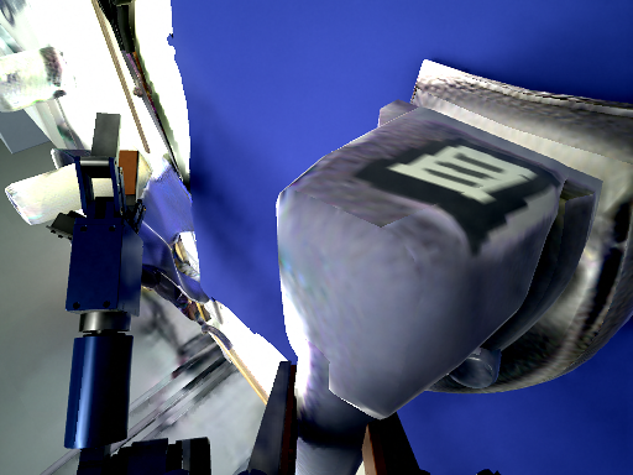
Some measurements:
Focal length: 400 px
How far back from the lens is the thin brown stick seen at [100, 22] (metres)?

0.476

What's the z-distance of the translucent bottle seen at [31, 74] from the camera (metres)?

0.654

Please report the distance between the lens and the wooden ruler seen at [234, 356]. Use metres.

0.828

I want to know how far pixel [524, 176] is from the camera. Use metres.

0.104

